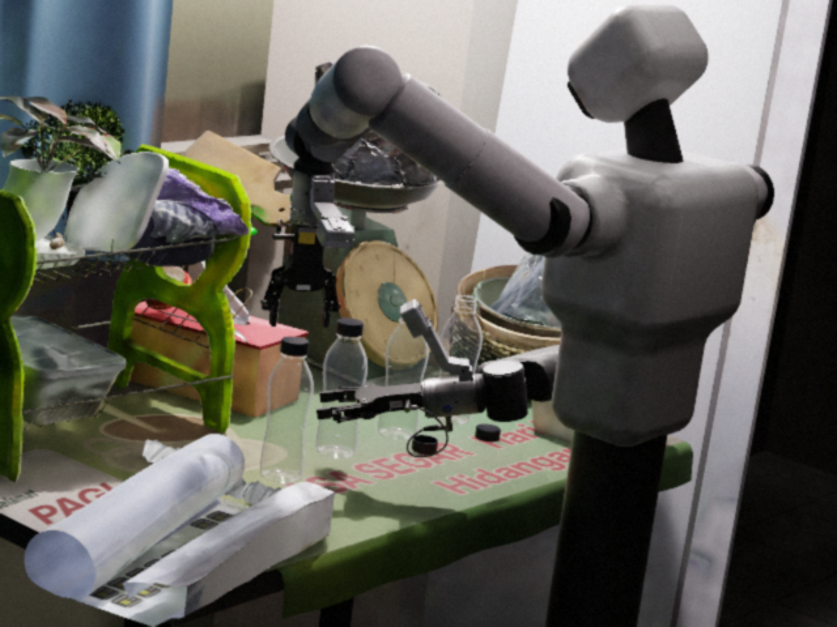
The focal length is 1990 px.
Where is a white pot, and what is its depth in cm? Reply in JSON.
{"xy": [42, 195], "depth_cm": 276.2}
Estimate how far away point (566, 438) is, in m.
3.19
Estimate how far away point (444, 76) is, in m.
3.64
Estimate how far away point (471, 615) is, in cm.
384.6
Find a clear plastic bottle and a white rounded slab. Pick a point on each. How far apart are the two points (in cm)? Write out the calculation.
Clear plastic bottle: at (281, 446), depth: about 284.6 cm
White rounded slab: at (117, 192), depth: about 287.0 cm
Gap across the image: about 43.7 cm
Depth gap = 287.0 - 284.6 = 2.4 cm
Distance = sqrt(gap across the image^2 + depth gap^2) = sqrt(43.7^2 + 2.4^2) = 43.8 cm
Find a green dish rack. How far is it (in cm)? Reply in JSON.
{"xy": [18, 248], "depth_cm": 266.8}
